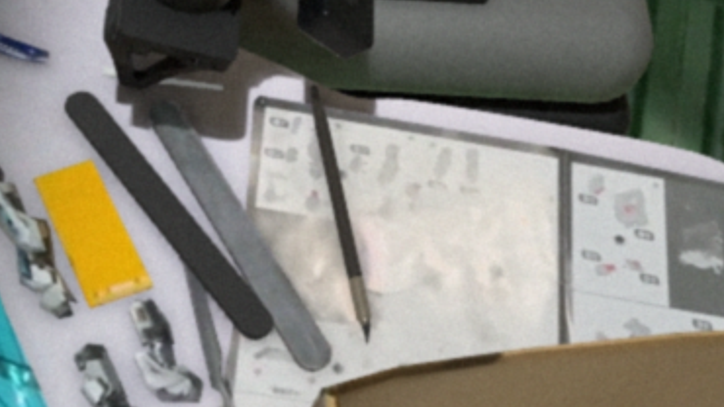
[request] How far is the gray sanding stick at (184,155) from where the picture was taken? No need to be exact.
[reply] 92 cm
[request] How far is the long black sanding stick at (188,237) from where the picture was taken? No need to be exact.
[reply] 89 cm
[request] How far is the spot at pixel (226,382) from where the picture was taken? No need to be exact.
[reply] 86 cm
